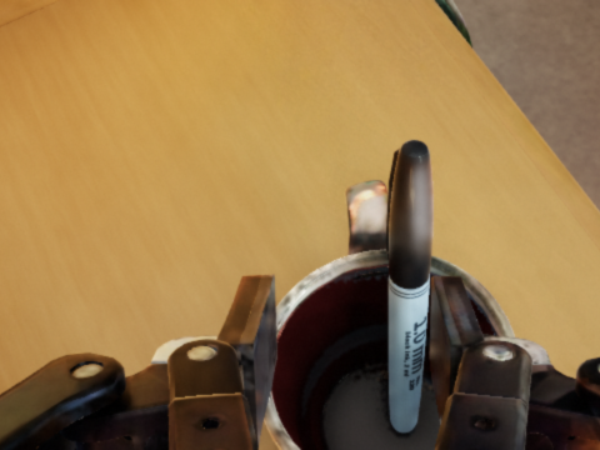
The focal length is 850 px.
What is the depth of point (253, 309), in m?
0.169
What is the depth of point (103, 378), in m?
0.137
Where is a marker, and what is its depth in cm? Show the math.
Location: (411, 353)
Edge pixels: (388, 354), (425, 354)
Size in the image = 425 - 388 = 37 px
Real size ≈ 1.2 cm
Depth = focal length × real size / size in the image = 850 × 1.2 / 37 = 27.6 cm
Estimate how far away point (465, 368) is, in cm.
14.0
